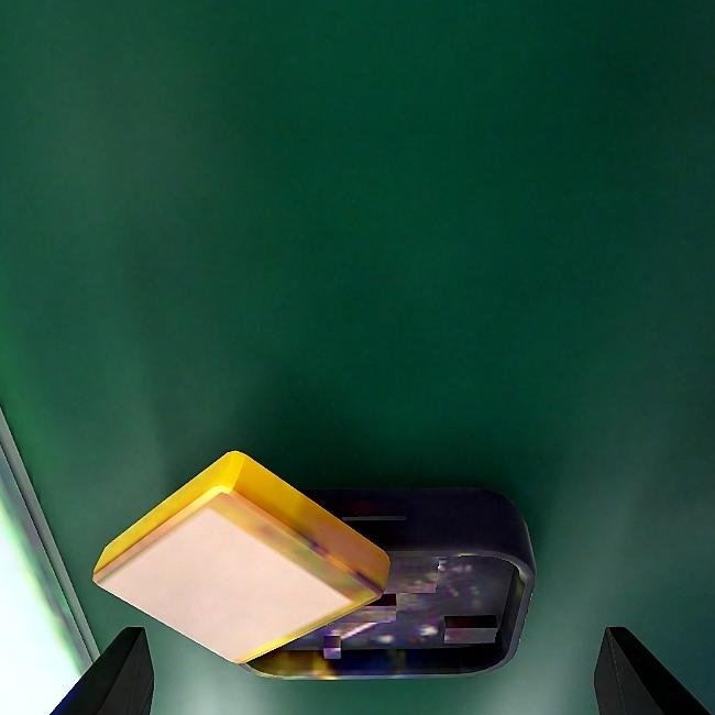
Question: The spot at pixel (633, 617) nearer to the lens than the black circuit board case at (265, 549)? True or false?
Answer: false

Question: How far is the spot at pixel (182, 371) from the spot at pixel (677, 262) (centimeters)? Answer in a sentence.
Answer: As the crow flies, the spot at pixel (182, 371) to the spot at pixel (677, 262) is 6.8 cm.

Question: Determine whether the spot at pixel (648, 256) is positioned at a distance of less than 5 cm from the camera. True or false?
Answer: false

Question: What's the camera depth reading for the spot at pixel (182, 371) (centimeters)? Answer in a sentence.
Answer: The camera sees the spot at pixel (182, 371) at a depth of 10.5 cm.

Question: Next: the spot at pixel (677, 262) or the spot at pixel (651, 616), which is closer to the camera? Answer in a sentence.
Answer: Looking at the spot at pixel (677, 262) and the spot at pixel (651, 616), the camera sits closer to the spot at pixel (677, 262).

